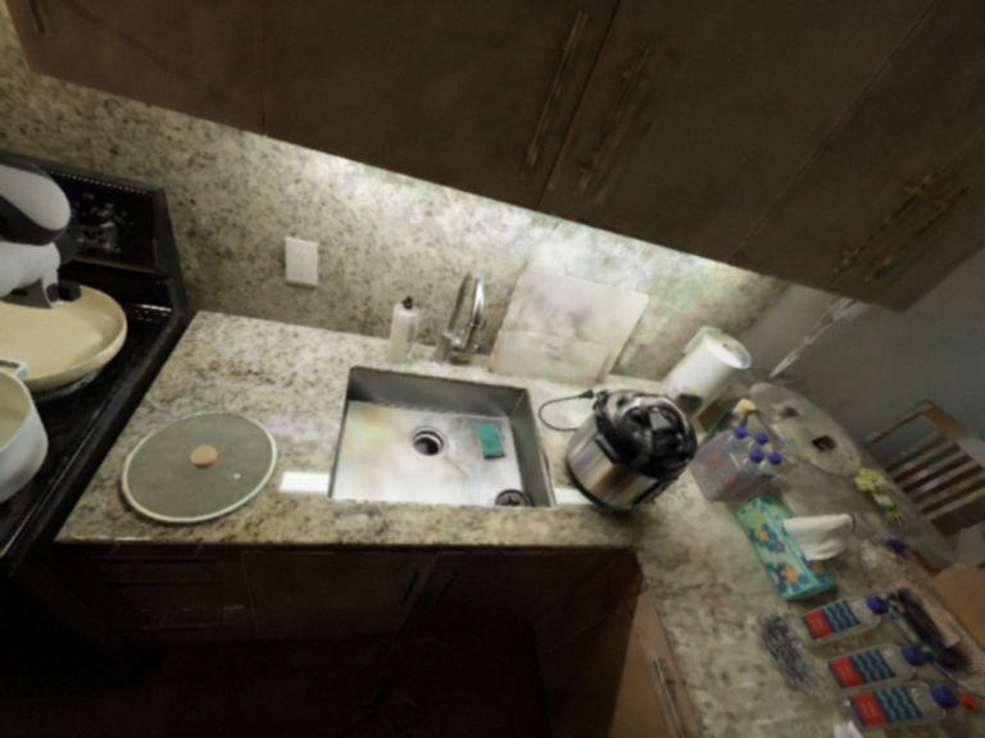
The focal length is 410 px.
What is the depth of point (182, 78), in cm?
51.2
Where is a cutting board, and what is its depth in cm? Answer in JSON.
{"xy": [577, 311], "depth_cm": 121.1}
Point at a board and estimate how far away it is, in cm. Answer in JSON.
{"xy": [572, 355], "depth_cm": 128.2}
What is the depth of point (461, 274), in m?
1.100
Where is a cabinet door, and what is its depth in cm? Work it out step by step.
Position in the image: (370, 598)
Edges: (251, 595), (416, 595)
Size in pixels = 416 - 251 = 165 px
Physical size ≈ 39.9 cm
Distance = focal length × physical size / size in pixels = 410 × 39.9 / 165 = 99.1 cm
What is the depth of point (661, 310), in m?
1.275
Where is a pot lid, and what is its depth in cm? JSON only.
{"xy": [185, 452], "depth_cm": 80.2}
